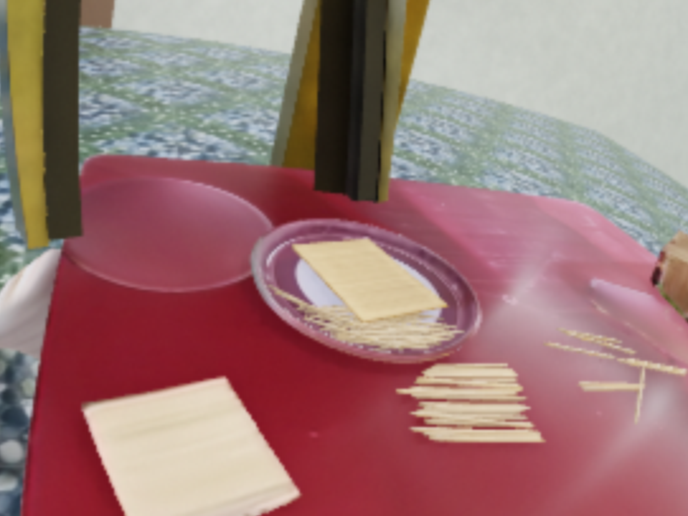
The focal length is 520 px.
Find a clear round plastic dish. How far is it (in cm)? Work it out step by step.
Location: (280, 273)
Opposite edges: (251, 253), (476, 328)
Span in pixels = sqrt((476 - 251)^2 + (328 - 253)^2) = 237 px
True span ≈ 14.3 cm
Depth = focal length * true span / span in pixels = 520 * 14.3 / 237 = 31.4 cm
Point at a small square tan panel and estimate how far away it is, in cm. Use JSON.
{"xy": [166, 484], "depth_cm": 16.9}
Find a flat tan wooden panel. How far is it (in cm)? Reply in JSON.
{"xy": [341, 265], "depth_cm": 33.1}
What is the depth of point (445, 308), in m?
0.32
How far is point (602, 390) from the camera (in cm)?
26.9
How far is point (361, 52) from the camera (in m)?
0.14
